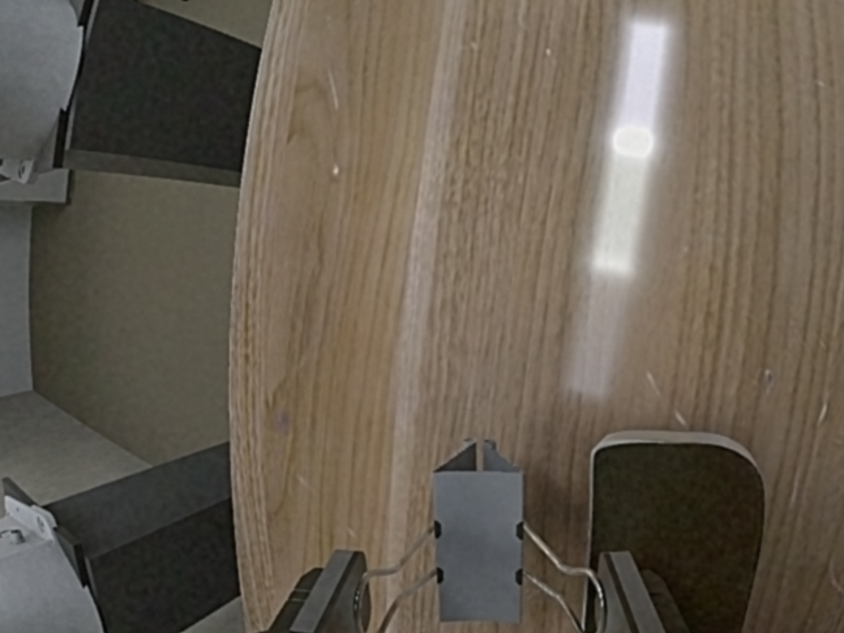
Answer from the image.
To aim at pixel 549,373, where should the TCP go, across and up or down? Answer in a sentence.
Aiming the tool tip at pixel 549,373 without moving forward requires 0.9 inches right and 1.5 inches up.
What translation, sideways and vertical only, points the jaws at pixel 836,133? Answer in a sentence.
You point straight at pixel 836,133 after moving 4.8 inches right and 5.1 inches up.
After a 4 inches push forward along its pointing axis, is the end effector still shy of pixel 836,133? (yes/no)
No.
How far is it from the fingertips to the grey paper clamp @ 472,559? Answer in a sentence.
Measured at the fingertips, my distance to the grey paper clamp @ 472,559 is 1.0 inches.
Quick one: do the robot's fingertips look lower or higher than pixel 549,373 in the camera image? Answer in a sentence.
In the camera image, the robot's fingertips appear lower than pixel 549,373.
